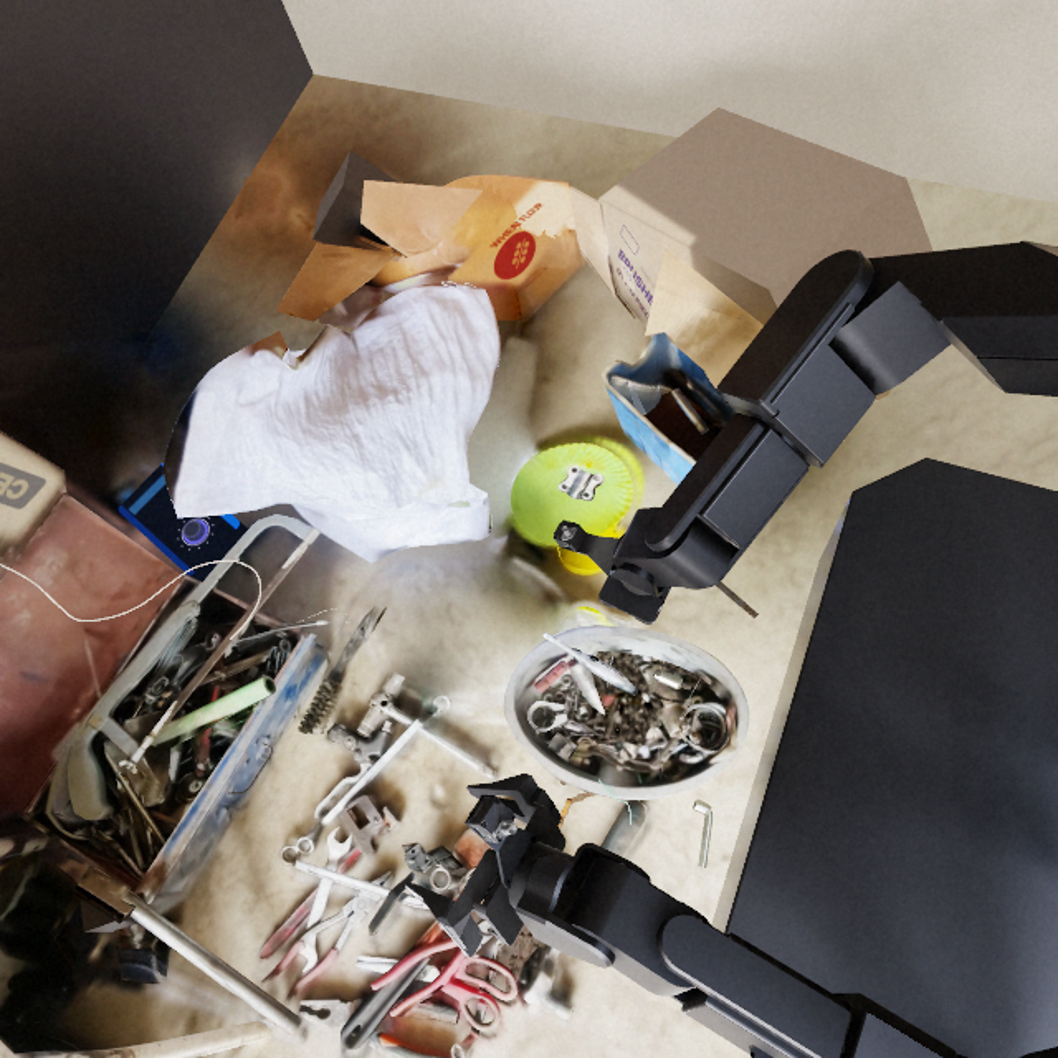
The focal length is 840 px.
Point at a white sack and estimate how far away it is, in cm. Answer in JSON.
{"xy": [354, 463], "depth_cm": 95.4}
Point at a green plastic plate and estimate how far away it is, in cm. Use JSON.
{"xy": [544, 509], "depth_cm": 120.3}
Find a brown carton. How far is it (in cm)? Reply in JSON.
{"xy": [384, 230], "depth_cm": 106.4}
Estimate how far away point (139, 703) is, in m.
1.133
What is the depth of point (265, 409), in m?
0.978
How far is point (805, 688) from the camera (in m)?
0.826
